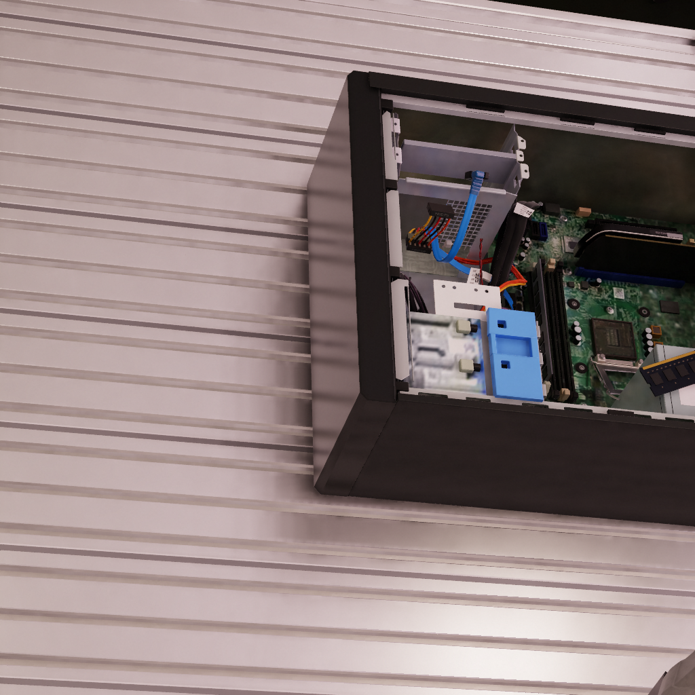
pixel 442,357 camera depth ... 5.1 ft.
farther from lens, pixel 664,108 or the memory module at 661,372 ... Pixel 664,108.
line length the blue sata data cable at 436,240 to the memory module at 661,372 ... 0.8 ft.
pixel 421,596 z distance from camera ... 5.3 ft.
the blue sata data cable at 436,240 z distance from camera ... 5.5 ft.
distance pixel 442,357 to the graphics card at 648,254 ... 1.1 ft.
